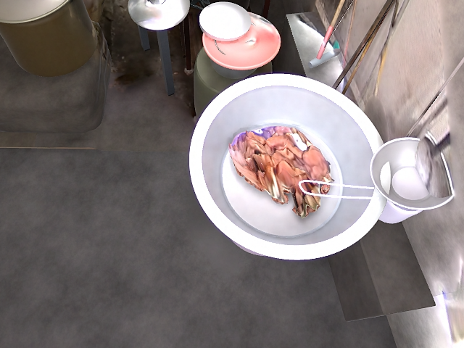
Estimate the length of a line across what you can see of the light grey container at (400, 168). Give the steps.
Actual size ≈ 27.3 cm
Opposite edges: (385, 142), (425, 210)
Size in pixels = √((425 − 385)² + (210 − 142)²) = 79 px
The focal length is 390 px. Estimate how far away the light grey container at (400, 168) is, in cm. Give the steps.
Depth = focal length × actual size / size in pixels = 390 × 27.3 / 79 = 134.8 cm
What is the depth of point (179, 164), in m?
2.187
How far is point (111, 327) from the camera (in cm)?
179.3
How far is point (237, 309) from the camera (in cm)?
184.5
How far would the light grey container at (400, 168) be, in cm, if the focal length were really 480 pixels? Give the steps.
Depth = focal length × actual size / size in pixels = 480 × 27.3 / 79 = 165.9 cm
